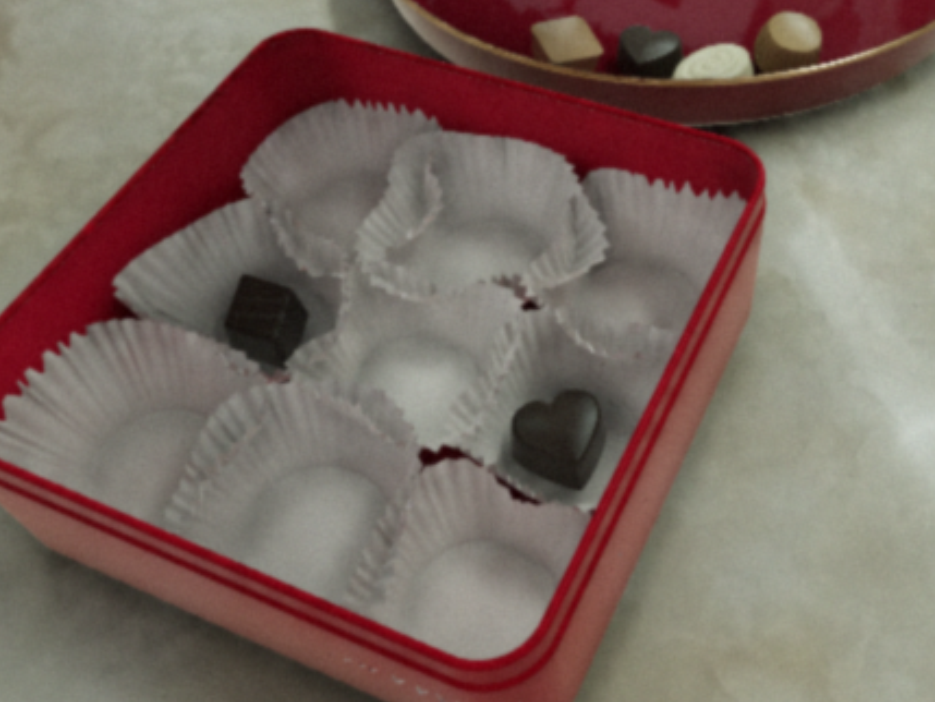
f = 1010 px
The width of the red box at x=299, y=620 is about 19.4cm.
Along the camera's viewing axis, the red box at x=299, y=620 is 24.3cm out.
